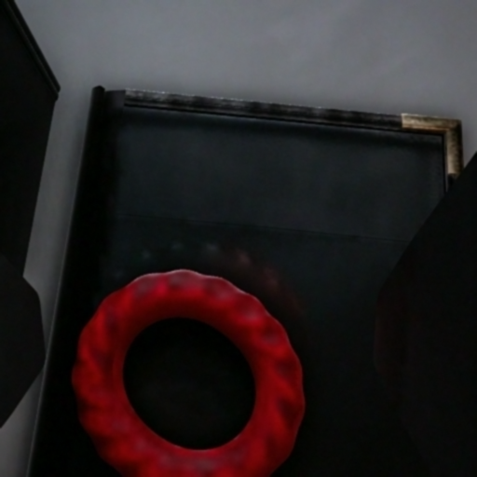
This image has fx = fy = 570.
fingertips—the red ring at (137, 449) distance in metres? Roughly 0.113 m
Check: point (324, 55) lies to the left of the end effector? No
From the fingertips, how far forward (along the gripper axis) is point (150, 452) in metres? Roughly 0.076 m
If you want to line up with point (39, 172), is it a left or a right move? Left
